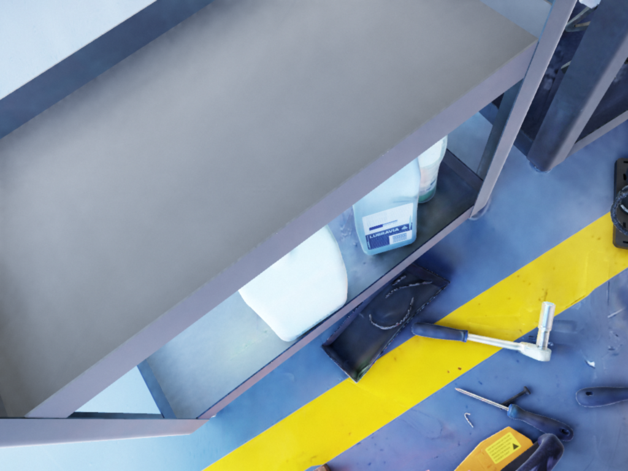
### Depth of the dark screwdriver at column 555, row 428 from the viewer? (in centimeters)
72.1 centimetres

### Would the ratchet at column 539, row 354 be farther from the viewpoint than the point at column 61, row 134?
yes

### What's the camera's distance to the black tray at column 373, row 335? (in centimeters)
84.9 centimetres

